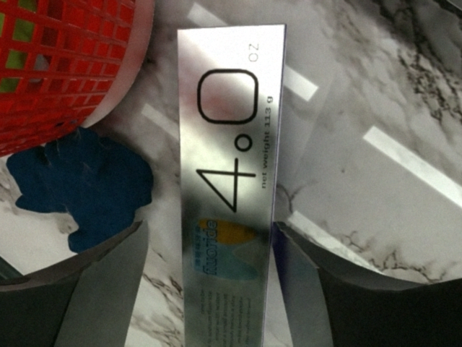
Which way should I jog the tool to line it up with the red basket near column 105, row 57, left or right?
Should be left.

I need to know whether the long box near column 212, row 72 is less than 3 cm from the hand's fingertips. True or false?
false

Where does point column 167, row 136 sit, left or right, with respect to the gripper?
left

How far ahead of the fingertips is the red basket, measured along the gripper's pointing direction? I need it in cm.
About 4.0 cm, forward only.

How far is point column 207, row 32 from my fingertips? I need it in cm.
8.8 cm from the fingertips.

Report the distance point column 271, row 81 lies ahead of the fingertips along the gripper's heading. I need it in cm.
Point column 271, row 81 is 2.0 cm ahead.

